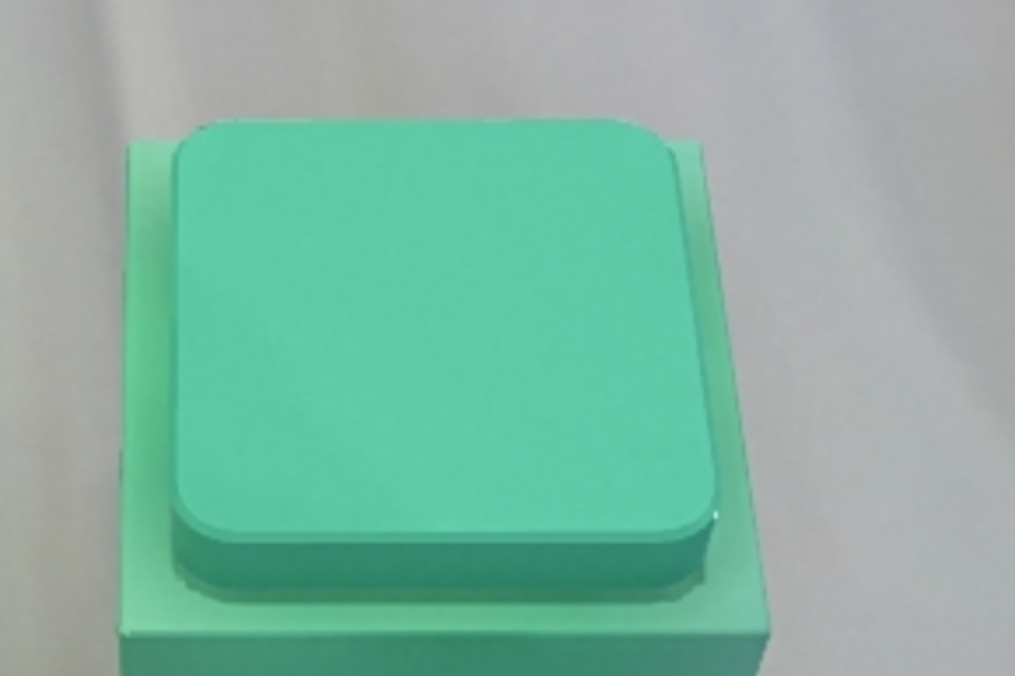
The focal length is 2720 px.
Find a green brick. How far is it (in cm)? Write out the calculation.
Position in the image: (435, 625)
Opposite edges: (119, 541), (759, 541)
Apparent span = 759 - 119 = 640 px
True span ≈ 3.2 cm
Depth = focal length × true span / apparent span = 2720 × 3.2 / 640 = 13.6 cm
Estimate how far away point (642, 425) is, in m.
0.132
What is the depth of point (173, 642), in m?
0.131
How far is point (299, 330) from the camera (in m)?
0.136
